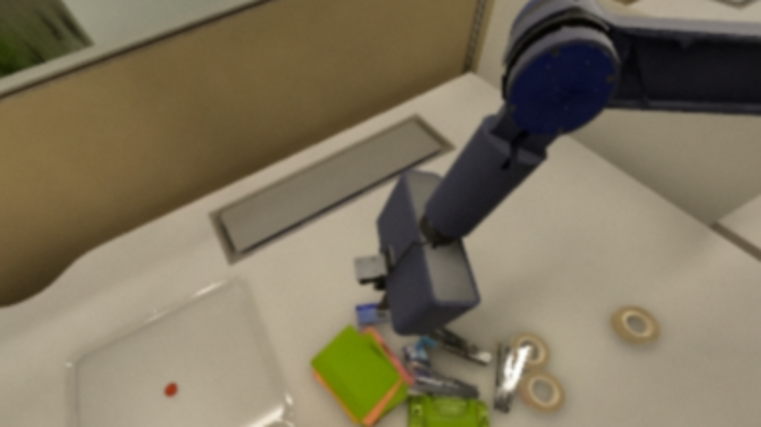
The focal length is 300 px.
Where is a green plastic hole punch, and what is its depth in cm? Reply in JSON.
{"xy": [449, 418], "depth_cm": 37.0}
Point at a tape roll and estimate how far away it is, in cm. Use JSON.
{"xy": [544, 352], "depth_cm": 40.6}
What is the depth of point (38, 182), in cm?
49.1
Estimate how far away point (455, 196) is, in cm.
22.2
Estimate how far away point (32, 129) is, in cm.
43.8
